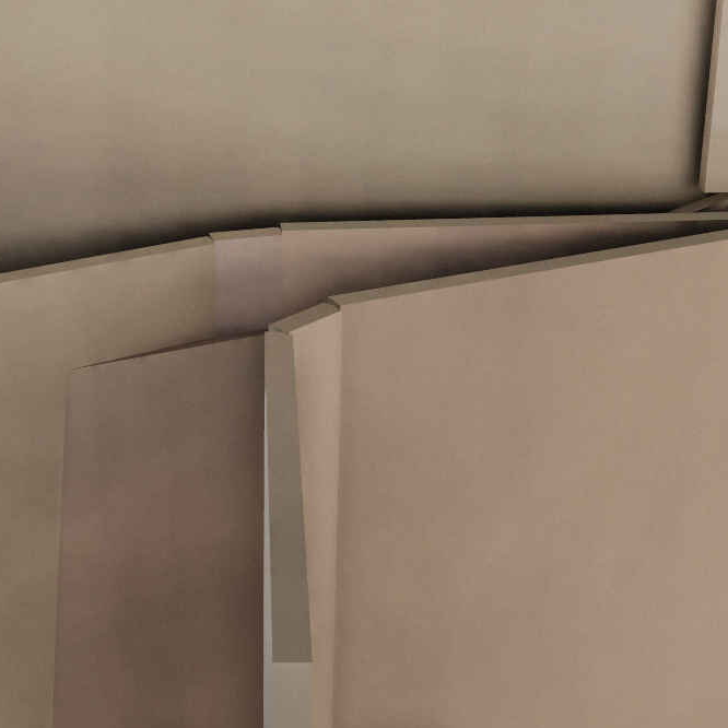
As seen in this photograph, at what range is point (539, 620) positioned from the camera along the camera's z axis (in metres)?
0.115

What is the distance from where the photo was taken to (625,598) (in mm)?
118

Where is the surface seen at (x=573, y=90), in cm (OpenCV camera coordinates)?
(1.4, -1.9, 11.7)

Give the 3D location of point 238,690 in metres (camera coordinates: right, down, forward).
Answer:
(-0.009, 0.025, 0.123)

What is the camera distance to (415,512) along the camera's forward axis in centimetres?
10.6

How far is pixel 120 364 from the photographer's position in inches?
4.31

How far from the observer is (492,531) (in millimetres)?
109

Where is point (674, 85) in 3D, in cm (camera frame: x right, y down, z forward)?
(2.1, -1.9, 11.7)

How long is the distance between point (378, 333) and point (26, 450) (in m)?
0.027

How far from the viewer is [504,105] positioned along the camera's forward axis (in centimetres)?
11.7

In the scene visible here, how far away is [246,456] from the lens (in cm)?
11.6

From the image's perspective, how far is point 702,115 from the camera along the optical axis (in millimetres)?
118

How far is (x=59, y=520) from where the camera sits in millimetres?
112
